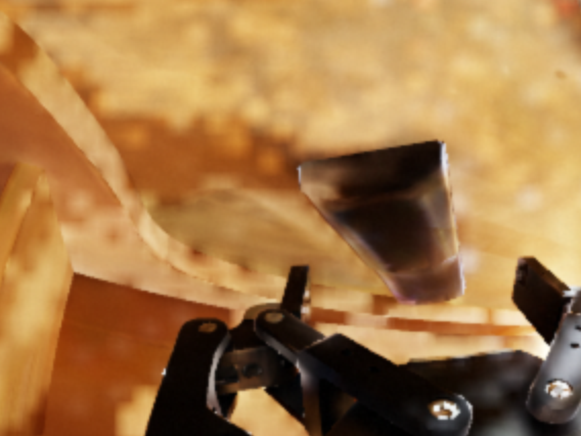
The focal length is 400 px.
Is the black elongated block at [406, 226] less than 40 mm from the gripper's fingertips? Answer yes or no. -> yes
The spot at [352, 207]: lateral and vertical shift needed to align the TCP? Tell me briefly. -> About 25 mm left and 26 mm up.
Is the spot at [391, 269] less than 40 mm from where the fingers end? Answer yes or no. -> no
Say whether the arm needs to shift left or right to align with the spot at [430, 260]. Tell me briefly. -> Easy: right.
